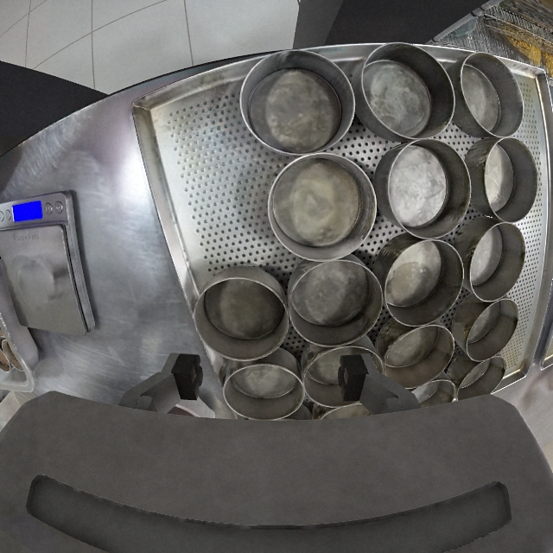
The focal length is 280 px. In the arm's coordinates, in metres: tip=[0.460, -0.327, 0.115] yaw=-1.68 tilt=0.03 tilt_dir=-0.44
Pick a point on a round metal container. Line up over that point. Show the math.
Round metal container: pixel (332, 225)
Going straight down, the gripper lands at: (271, 299)
Offset right in the image: about 0.042 m
Offset up in the image: about 0.055 m
Image right, in the arm's axes = (cos(yaw), sin(yaw)) = (cos(-1.68), sin(-1.68)) = (-0.109, -0.994)
Image up, in the arm's axes = (-sin(yaw), cos(yaw)) = (0.994, -0.109)
Move = offset right * image right + offset up * image up = 0.042 * (-0.109, -0.994) + 0.055 * (0.994, -0.109) = (0.050, -0.048) m
Goal = tip + move = (0.460, -0.327) + (0.050, -0.048) = (0.510, -0.375) m
Distance to move = sqrt(0.050^2 + (-0.048)^2) = 0.069 m
Lined up before moving (within 0.02 m)? 0.069 >= 0.02, so no
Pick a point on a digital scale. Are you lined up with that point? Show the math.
Digital scale: pixel (42, 256)
Going straight down, the gripper lands at: (271, 299)
Offset right in the image: about -0.192 m
Offset up in the image: about 0.042 m
Image right, in the arm's axes = (cos(yaw), sin(yaw)) = (cos(-1.68), sin(-1.68)) = (-0.109, -0.994)
Image up, in the arm's axes = (-sin(yaw), cos(yaw)) = (0.994, -0.109)
Move = offset right * image right + offset up * image up = -0.192 * (-0.109, -0.994) + 0.042 * (0.994, -0.109) = (0.063, 0.186) m
Goal = tip + move = (0.460, -0.327) + (0.063, 0.186) = (0.523, -0.141) m
Distance to move = sqrt(0.063^2 + 0.186^2) = 0.196 m
Lined up (within 0.02 m)? 0.196 >= 0.02, so no
